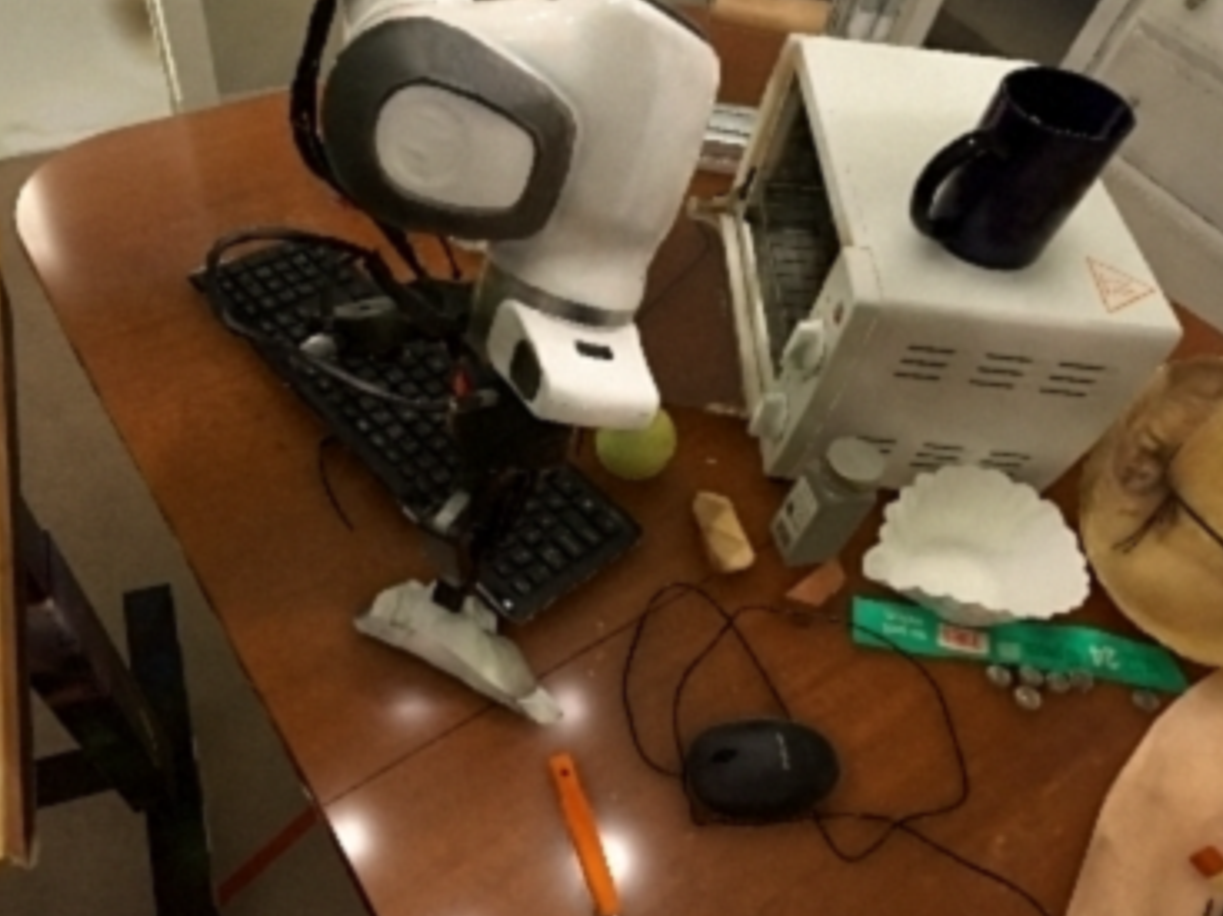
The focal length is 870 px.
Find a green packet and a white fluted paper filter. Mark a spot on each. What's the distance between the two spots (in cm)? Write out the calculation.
Green packet: at (1061, 644), depth: about 65.6 cm
White fluted paper filter: at (1034, 564), depth: about 68.3 cm
Gap in the image plane: about 6.0 cm
Depth gap = 68.3 - 65.6 = 2.7 cm
Distance = sqrt(gap in the image plane^2 + depth gap^2) = sqrt(6.0^2 + 2.7^2) = 6.6 cm
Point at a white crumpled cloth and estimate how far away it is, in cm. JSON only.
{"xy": [478, 651], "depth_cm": 57.7}
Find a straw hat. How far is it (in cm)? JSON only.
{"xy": [1198, 474], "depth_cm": 65.9}
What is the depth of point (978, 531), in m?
0.700
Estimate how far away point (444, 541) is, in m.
0.487
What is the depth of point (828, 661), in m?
0.642
